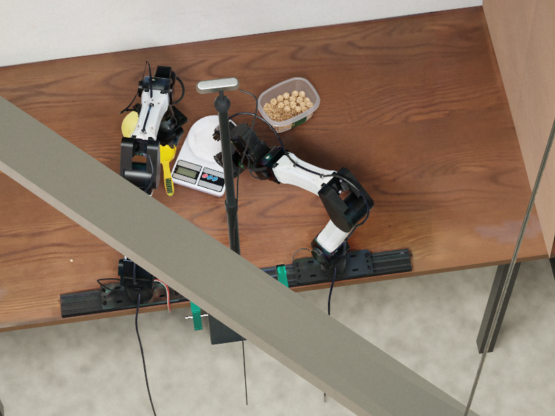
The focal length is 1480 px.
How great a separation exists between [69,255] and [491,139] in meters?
1.179

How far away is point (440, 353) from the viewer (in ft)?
14.880

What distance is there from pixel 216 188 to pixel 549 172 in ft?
2.880

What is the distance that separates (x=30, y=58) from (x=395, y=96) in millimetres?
1024

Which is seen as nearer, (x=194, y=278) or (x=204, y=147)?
(x=194, y=278)

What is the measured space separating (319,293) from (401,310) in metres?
0.261

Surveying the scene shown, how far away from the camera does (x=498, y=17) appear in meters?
4.019

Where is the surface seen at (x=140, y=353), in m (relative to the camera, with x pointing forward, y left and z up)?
(4.540, 0.421, -0.446)

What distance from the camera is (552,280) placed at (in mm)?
4650

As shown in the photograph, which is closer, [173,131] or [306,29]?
[173,131]

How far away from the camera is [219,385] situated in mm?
4489

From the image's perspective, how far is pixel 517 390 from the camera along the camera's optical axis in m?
4.477

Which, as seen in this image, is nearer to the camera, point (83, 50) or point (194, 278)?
point (194, 278)

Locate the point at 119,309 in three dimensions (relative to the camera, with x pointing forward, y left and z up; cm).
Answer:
(379.1, 40.5, -26.0)

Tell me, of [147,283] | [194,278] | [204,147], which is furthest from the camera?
[204,147]

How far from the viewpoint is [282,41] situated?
13.744ft

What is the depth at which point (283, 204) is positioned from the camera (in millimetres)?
3943

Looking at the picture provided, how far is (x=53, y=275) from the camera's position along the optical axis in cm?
384.7

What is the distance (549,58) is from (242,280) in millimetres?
1834

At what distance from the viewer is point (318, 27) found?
421.1 cm

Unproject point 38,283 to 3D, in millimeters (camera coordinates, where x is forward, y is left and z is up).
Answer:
(3836, 620, -196)

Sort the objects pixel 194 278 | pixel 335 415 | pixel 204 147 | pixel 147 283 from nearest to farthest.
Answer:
1. pixel 194 278
2. pixel 147 283
3. pixel 204 147
4. pixel 335 415

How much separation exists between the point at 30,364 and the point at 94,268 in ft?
2.599
